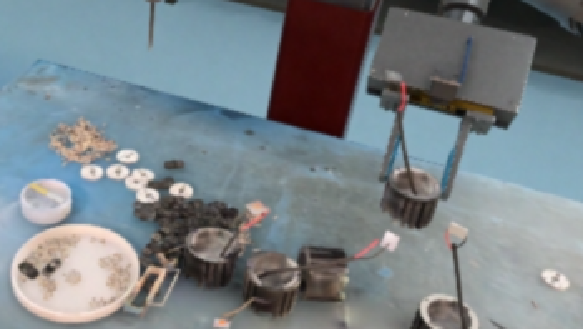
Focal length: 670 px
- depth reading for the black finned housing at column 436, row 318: 64.5 centimeters
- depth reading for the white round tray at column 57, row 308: 57.7 centimeters
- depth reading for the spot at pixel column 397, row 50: 70.4 centimeters
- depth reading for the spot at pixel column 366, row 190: 80.9 centimeters
